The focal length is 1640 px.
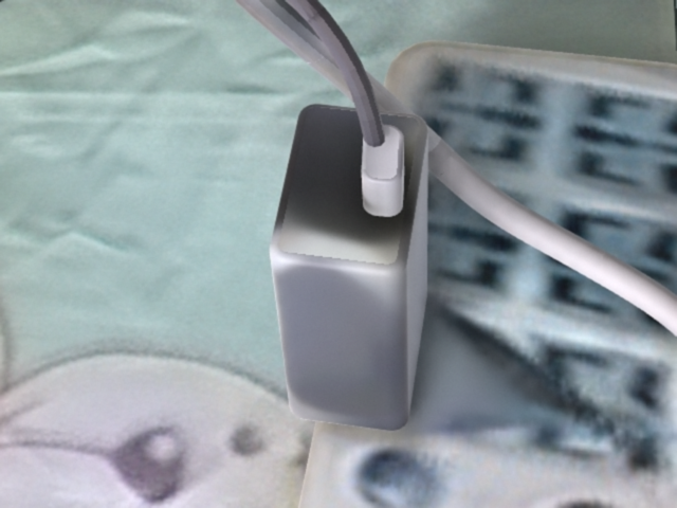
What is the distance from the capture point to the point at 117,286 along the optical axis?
0.449 meters

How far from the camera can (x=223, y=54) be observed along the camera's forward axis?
0.497 metres

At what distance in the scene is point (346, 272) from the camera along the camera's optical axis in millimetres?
327

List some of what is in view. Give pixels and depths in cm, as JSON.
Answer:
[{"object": "power cord", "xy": [630, 282], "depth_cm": 38.5}, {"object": "dark charging cable", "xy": [390, 149], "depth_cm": 31.6}]

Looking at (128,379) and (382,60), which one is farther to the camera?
(382,60)

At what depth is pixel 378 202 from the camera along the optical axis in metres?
0.321

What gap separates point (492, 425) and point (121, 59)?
18.4 centimetres

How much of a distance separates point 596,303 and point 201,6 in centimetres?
17.7

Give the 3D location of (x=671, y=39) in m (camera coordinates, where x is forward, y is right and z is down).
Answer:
(0.494, 0.100, -0.065)

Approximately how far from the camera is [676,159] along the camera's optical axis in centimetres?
42.2

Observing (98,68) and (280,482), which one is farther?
(98,68)

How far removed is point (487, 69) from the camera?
1.451 feet

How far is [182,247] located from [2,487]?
0.277ft

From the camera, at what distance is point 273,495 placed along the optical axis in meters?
0.412

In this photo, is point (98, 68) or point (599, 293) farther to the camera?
point (98, 68)

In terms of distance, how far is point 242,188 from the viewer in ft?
1.532

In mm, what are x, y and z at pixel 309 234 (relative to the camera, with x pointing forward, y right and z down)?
(330, -6, -4)

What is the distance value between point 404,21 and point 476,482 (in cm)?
18.0
